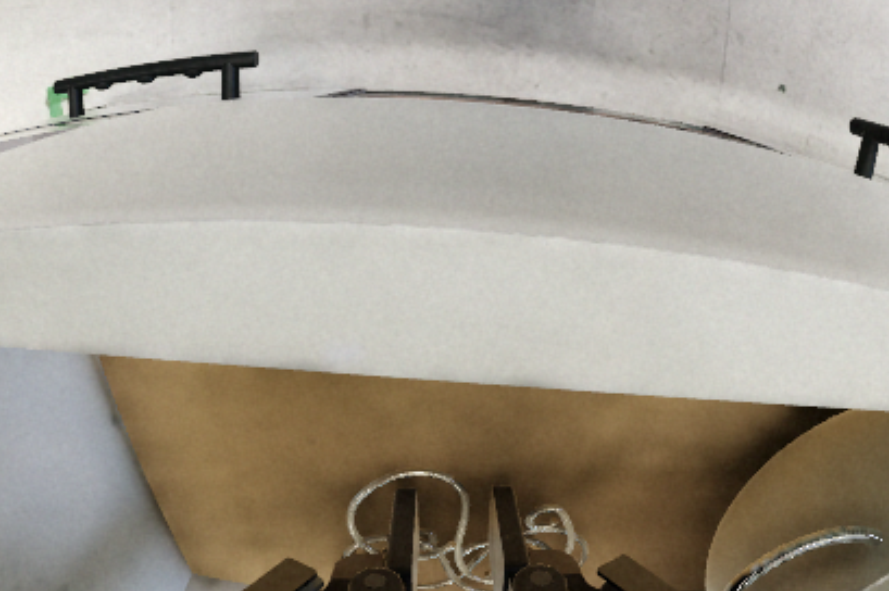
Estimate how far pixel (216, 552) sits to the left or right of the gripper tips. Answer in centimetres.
Best guess: 8.4 centimetres to the left.
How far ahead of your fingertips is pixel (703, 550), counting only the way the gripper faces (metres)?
Approximately 0.012 metres.
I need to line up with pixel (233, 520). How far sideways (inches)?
Best guess: 2.8 inches to the left.
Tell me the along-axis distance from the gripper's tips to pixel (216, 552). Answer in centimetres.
1.2 centimetres ahead.
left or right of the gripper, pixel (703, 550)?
I'd say right.
